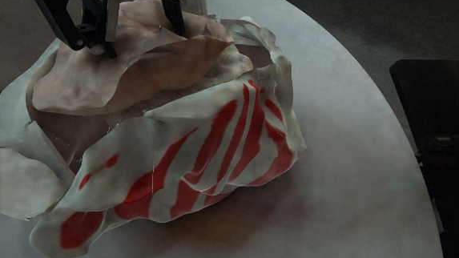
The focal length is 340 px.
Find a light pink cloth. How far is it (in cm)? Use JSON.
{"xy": [141, 72], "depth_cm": 27.2}
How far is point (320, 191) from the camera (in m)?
0.403
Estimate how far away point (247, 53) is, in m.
0.481
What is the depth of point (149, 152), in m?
0.238
